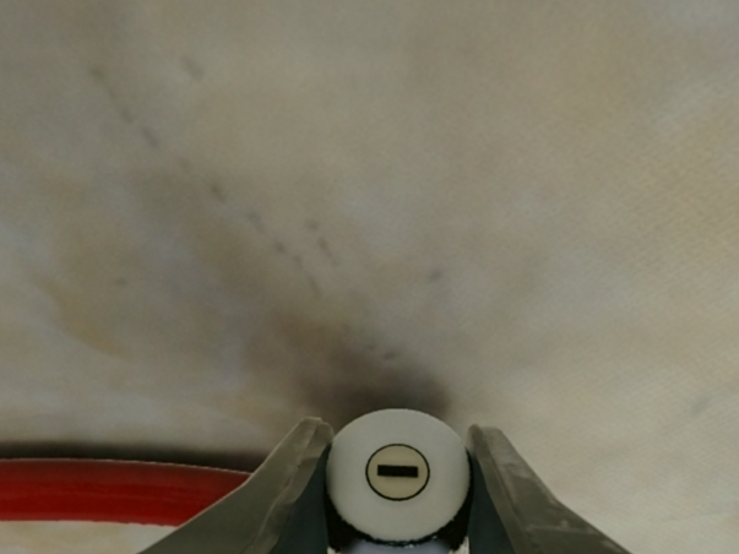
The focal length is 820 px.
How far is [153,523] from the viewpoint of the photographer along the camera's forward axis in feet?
0.536

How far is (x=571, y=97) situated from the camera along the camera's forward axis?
0.105m

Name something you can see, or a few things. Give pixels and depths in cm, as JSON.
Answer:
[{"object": "red cable lock", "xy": [394, 498], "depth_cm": 12.6}]

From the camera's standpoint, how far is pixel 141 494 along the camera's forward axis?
0.161 meters

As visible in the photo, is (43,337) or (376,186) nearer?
(376,186)

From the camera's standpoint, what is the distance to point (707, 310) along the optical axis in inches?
5.20

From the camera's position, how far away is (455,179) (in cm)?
11.5

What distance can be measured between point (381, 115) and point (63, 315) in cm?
6.8

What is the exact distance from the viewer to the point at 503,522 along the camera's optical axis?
0.311 ft

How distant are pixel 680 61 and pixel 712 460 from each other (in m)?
0.094

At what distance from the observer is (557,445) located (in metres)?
0.161

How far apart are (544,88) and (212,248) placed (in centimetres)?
5.5

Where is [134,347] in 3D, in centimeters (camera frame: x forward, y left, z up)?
(14.5, 4.1, -1.2)

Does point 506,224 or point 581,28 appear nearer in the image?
point 581,28

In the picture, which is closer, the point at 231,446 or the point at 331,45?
the point at 331,45

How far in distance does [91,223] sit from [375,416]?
0.178 feet

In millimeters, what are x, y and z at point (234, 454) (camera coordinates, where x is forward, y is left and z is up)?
(168, 28, -36)

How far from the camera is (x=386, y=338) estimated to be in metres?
0.140
